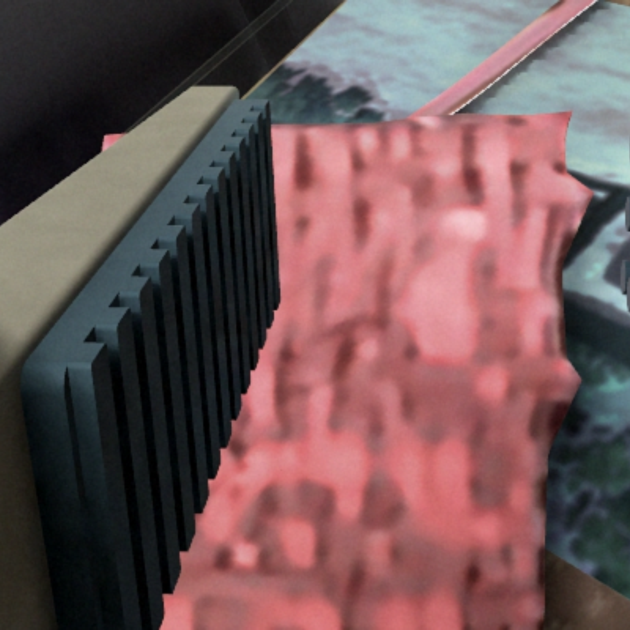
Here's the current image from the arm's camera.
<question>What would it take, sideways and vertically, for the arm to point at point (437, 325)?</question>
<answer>Left: 0.002 m, down: 0.047 m.</answer>
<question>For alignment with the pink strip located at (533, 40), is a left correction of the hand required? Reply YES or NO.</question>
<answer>NO.</answer>
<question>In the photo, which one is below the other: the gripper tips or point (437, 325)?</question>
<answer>Point (437, 325).</answer>
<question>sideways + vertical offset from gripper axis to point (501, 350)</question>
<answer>Right: 0.009 m, down: 0.049 m.</answer>
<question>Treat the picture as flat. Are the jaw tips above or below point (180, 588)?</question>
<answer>Above.</answer>
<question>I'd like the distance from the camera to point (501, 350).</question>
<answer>~0.189 m.</answer>
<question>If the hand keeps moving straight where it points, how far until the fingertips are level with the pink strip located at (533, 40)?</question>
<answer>~0.170 m.</answer>
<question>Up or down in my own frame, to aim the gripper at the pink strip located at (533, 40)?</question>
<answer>Down.</answer>
